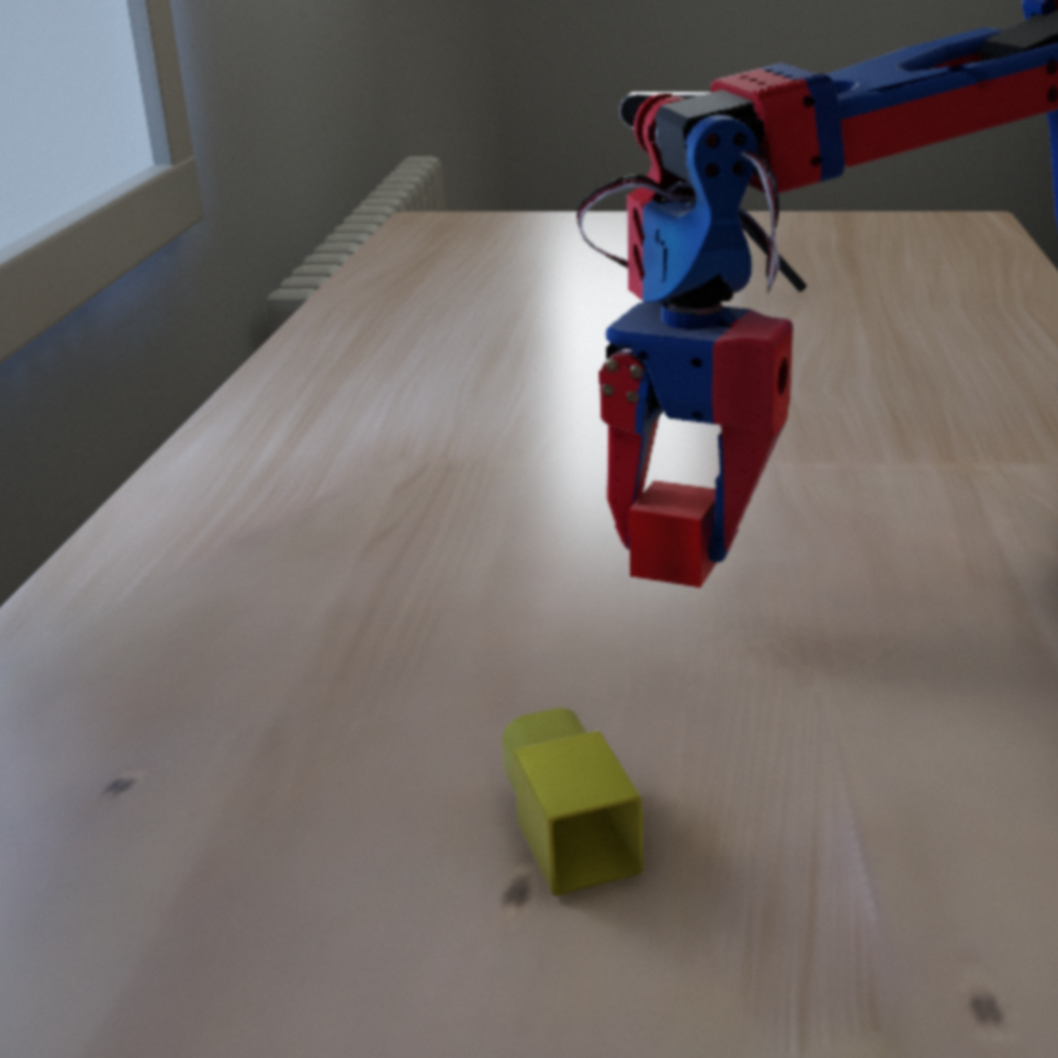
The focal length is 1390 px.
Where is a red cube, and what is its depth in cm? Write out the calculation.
Pixel: (682, 559)
Opposite edges: (672, 483), (672, 583)
Span in the image = 583 - 483 = 100 px
True span ≈ 4.2 cm
Depth = focal length * true span / span in the image = 1390 * 4.2 / 100 = 58.4 cm
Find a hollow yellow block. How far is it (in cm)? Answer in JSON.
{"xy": [555, 810], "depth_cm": 43.1}
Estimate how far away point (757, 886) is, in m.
0.446
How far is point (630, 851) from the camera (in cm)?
45.6
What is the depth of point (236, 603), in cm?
62.3
